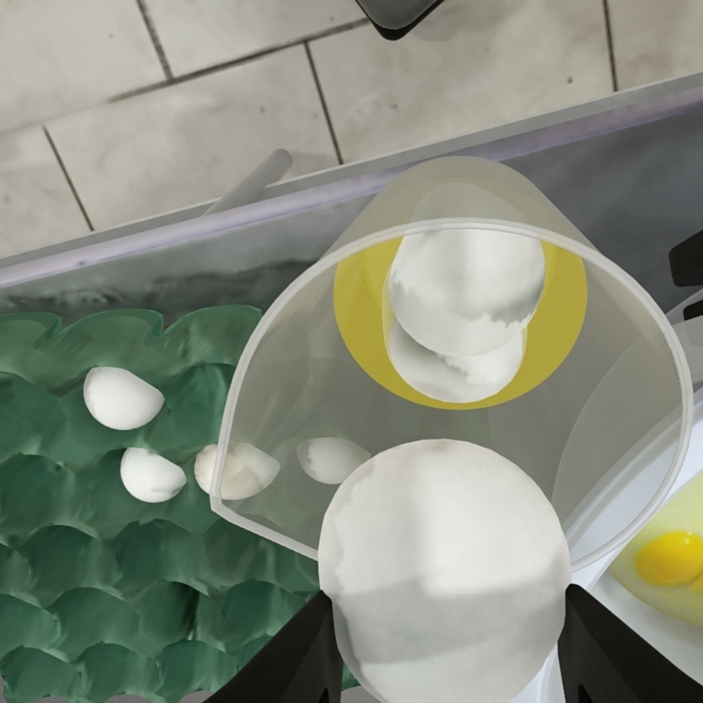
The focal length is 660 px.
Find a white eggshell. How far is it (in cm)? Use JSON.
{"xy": [449, 611], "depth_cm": 9.1}
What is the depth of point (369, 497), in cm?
10.1
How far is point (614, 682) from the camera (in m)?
0.076
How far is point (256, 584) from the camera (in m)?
0.423
